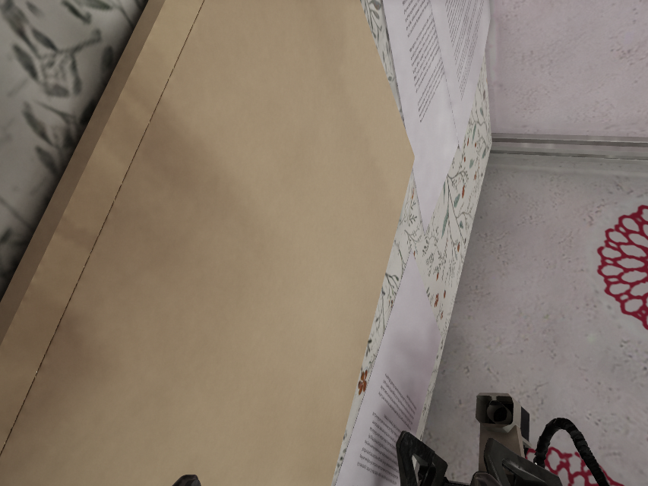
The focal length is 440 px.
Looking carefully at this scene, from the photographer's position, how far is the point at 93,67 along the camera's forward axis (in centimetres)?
12.0

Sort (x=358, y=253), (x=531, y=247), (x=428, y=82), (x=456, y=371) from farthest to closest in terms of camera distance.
(x=531, y=247) → (x=456, y=371) → (x=428, y=82) → (x=358, y=253)

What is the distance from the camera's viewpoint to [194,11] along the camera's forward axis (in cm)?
12.6

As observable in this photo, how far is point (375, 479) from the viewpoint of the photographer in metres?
0.385

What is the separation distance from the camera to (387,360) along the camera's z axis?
0.369 metres

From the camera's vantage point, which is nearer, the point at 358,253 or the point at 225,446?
the point at 225,446

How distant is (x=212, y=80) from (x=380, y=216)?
0.179 m

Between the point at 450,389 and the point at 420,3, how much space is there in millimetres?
486

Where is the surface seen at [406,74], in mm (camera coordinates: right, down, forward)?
(59, -122, 316)

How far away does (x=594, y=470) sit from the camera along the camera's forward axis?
1.247 feet

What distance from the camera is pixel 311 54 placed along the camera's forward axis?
18.5cm

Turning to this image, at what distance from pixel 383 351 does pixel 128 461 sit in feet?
0.825

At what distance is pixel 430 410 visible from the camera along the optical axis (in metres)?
0.604

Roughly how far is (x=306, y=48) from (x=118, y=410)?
14.6cm

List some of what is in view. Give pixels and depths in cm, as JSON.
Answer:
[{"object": "white printed paper", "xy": [421, 67], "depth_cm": 34.3}]

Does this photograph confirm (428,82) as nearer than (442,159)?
Yes

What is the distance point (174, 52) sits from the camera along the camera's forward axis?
4.81 inches

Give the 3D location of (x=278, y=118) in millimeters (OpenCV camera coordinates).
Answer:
(-17, -48, 171)
